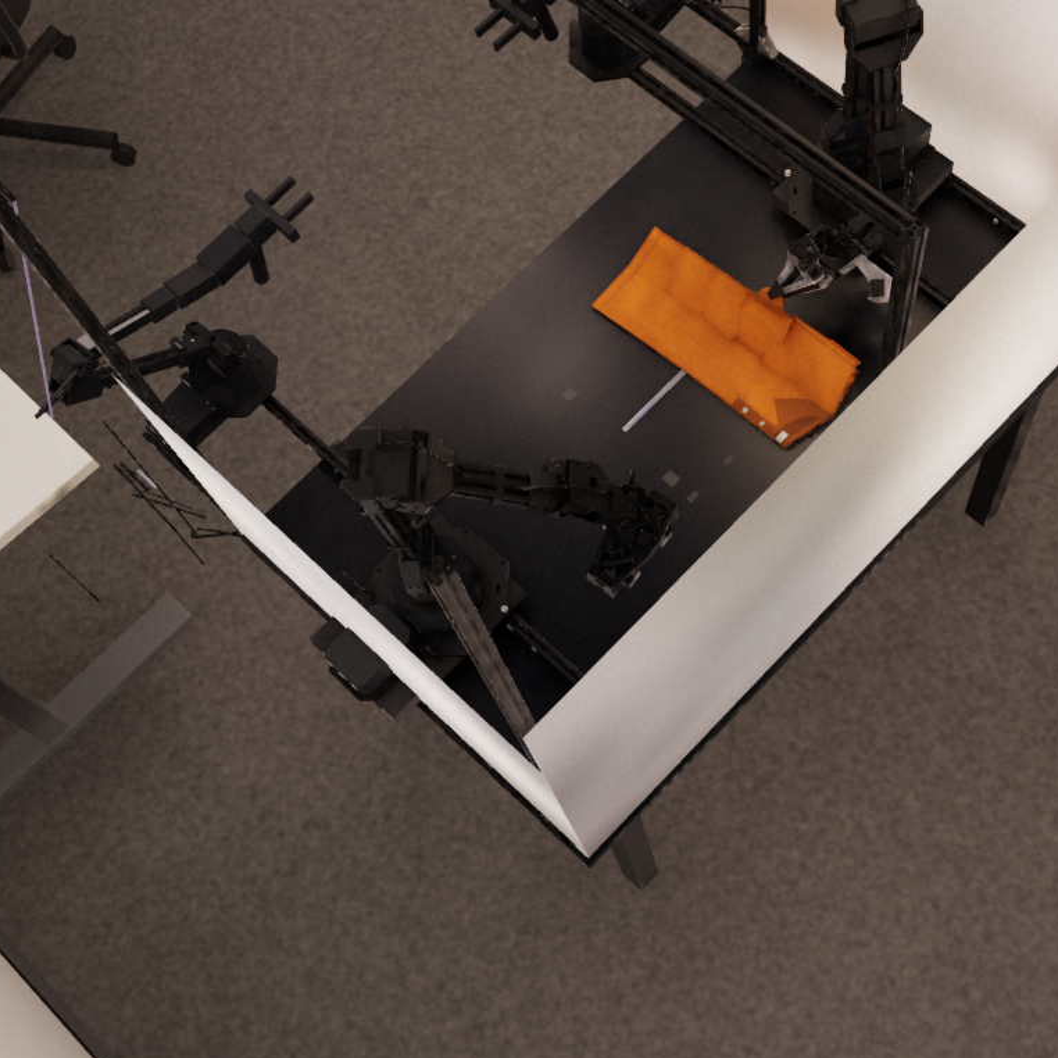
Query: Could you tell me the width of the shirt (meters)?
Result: 0.18 m
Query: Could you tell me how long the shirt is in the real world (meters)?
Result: 0.42 m
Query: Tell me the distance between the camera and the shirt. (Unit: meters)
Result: 2.33 m
